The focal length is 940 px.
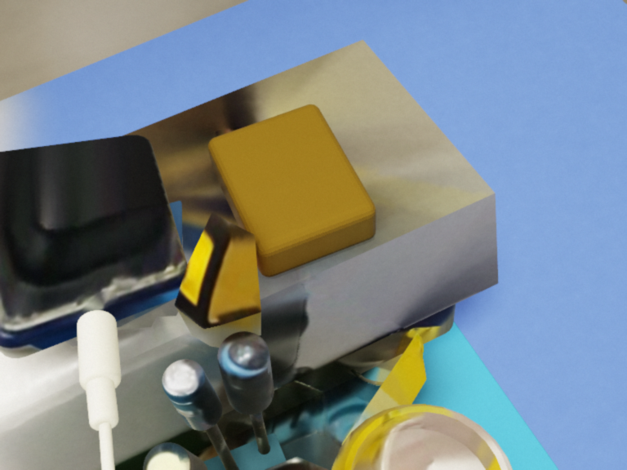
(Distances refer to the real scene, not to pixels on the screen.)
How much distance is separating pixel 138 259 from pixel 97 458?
0.355ft

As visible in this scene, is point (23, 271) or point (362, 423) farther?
point (362, 423)

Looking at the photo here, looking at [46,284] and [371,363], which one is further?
[371,363]

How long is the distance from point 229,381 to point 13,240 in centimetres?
11.6

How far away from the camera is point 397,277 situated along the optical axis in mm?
465

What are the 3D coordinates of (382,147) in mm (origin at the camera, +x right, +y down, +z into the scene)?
(35, -45, 479)

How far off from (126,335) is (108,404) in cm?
7.2

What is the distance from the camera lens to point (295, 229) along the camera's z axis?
16.59 inches

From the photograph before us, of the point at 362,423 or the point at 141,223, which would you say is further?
the point at 362,423

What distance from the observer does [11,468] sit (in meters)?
0.428

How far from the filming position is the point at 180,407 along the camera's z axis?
0.389 m

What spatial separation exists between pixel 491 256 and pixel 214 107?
166 mm

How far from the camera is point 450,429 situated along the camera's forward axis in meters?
0.452

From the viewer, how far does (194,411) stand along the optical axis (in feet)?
1.286

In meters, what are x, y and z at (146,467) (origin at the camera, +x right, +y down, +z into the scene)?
(-0.068, 0.095, 0.385)

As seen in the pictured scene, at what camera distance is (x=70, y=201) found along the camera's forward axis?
427 mm

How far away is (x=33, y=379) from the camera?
1.363ft
